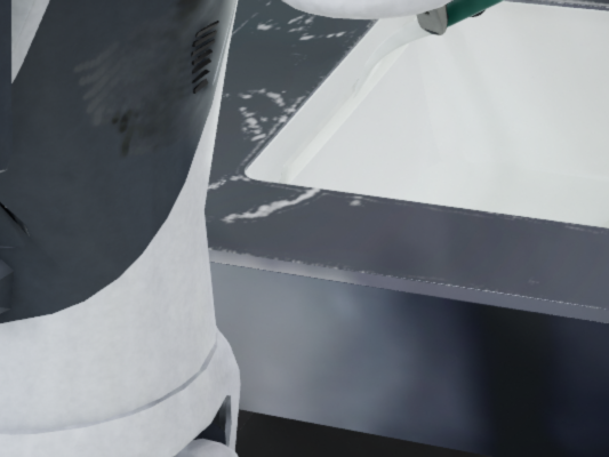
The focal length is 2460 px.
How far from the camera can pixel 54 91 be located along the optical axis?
1.327 metres

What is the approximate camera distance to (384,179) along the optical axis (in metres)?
2.035

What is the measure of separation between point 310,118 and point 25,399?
1.748ft

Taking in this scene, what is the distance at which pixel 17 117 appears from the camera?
133.0 cm

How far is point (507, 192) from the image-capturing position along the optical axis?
205.1 cm

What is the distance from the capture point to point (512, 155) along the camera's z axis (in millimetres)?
2065

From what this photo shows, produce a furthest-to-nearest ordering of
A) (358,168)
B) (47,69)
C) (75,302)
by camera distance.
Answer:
(358,168), (75,302), (47,69)

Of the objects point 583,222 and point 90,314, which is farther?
point 583,222

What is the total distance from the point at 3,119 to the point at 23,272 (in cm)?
20.1

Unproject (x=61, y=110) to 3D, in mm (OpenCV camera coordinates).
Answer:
(-132, -64, 1338)

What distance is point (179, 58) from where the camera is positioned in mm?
1383

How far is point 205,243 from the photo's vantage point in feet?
4.977

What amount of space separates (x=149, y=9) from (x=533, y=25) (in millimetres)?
719

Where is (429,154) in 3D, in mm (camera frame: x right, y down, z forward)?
(105, -62, 2086)

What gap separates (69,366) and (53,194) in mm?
120

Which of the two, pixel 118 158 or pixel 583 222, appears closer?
pixel 118 158

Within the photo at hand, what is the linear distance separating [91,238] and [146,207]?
0.038m

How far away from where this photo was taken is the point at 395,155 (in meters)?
2.050

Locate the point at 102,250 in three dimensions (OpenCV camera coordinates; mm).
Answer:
(-116, 13, 1418)

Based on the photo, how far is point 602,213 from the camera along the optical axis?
200.4 centimetres

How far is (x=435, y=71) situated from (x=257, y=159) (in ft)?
0.885

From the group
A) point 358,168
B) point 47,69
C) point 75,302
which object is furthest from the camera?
point 358,168

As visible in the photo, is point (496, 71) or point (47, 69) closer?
point (47, 69)
